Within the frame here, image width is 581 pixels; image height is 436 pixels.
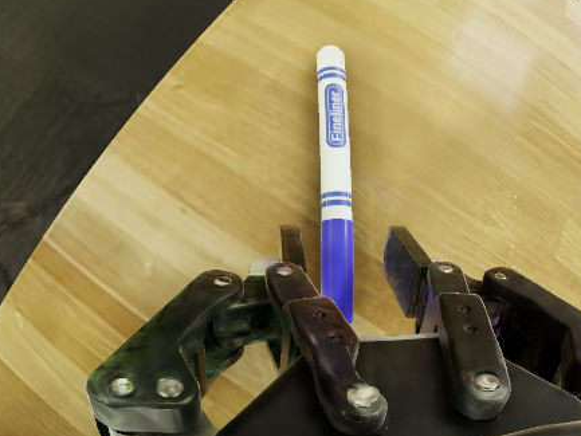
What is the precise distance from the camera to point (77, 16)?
3.498 ft

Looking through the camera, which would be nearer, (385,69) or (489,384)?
(489,384)

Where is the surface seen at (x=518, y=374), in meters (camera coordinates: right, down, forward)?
(0.053, 0.037, 0.082)

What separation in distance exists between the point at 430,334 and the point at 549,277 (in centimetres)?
14.0

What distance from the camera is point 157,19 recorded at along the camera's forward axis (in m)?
1.076

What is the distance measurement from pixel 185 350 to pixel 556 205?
0.695ft

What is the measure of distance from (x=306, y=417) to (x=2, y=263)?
3.642 feet

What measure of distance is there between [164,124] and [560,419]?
199 millimetres

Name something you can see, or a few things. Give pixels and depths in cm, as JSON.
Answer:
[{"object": "white marker", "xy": [329, 120], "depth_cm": 18.9}]

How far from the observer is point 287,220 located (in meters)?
0.191

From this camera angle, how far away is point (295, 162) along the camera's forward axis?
0.197 metres

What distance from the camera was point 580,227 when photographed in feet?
0.661

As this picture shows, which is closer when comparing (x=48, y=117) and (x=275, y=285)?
(x=275, y=285)

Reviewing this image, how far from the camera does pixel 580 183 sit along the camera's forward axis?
0.208 metres

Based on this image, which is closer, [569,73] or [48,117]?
[569,73]

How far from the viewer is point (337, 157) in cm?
18.4

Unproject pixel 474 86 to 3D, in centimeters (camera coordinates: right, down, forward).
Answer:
(10.8, -7.5, 21.6)

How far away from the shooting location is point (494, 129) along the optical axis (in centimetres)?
21.1
